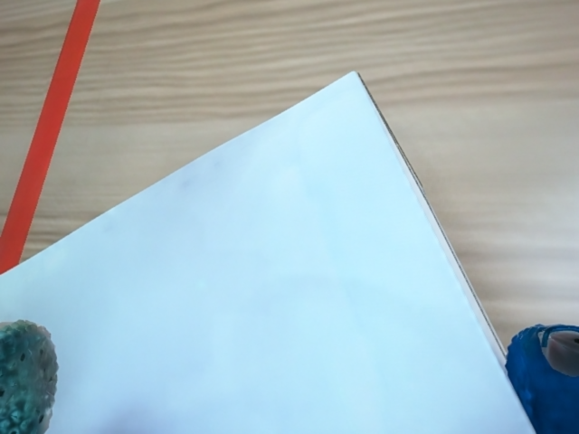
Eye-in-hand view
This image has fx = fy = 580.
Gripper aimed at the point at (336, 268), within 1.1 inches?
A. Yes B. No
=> A
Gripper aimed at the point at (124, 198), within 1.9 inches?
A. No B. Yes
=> A
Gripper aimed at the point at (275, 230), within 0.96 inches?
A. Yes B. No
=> A
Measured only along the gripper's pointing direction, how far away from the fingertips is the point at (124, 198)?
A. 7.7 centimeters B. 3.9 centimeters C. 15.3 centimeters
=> C
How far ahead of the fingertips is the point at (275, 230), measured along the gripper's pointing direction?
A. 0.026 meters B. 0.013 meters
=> A
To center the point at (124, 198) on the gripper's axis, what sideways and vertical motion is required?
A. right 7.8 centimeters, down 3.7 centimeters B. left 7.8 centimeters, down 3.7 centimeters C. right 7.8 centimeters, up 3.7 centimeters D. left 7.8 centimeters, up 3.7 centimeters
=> B
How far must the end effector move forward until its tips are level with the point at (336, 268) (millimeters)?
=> 13 millimeters
